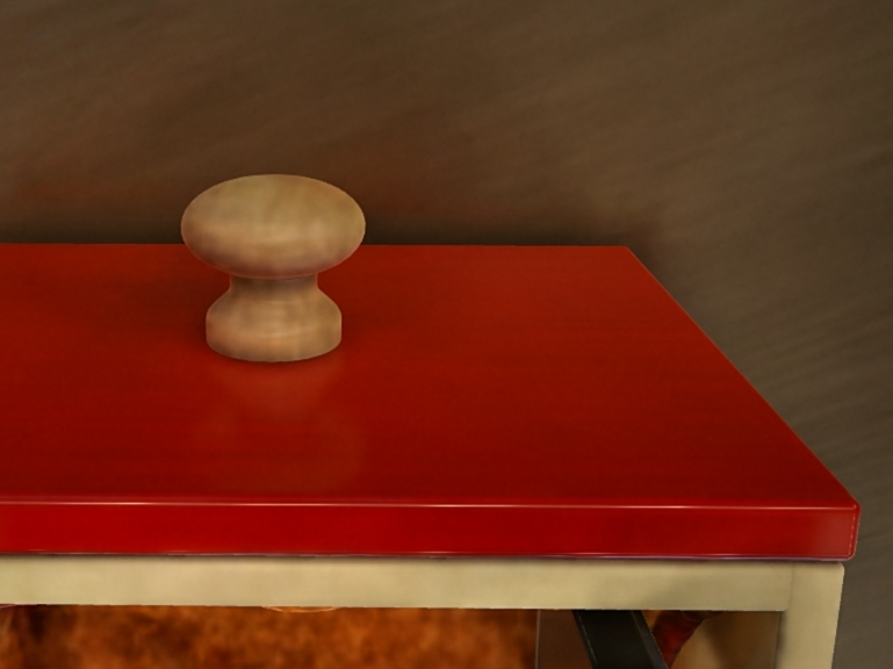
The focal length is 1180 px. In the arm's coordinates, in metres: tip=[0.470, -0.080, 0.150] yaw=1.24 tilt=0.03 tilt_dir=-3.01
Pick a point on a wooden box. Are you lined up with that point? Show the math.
Wooden box: pixel (209, 371)
Spot straight below the gripper: (269, 386)
Gap right in the picture ≈ -0.005 m
Gap up in the picture ≈ 0.023 m
Picture right, in the arm's axes = (cos(yaw), sin(yaw)) = (cos(1.24), sin(1.24)) = (0.325, 0.946)
Picture up, in the arm's axes = (-sin(yaw), cos(yaw)) = (-0.946, 0.325)
Move = gap right · picture right + gap up · picture up = -0.005 · (0.325, 0.946) + 0.023 · (-0.946, 0.325) = (-0.023, 0.003) m
Target = tip + move = (0.470, -0.080) + (-0.023, 0.003) = (0.447, -0.077) m
Distance to move = √((-0.023)² + 0.003²) = 0.023 m
Lined up (within 0.02 m)? 0.023 ≥ 0.02, so no
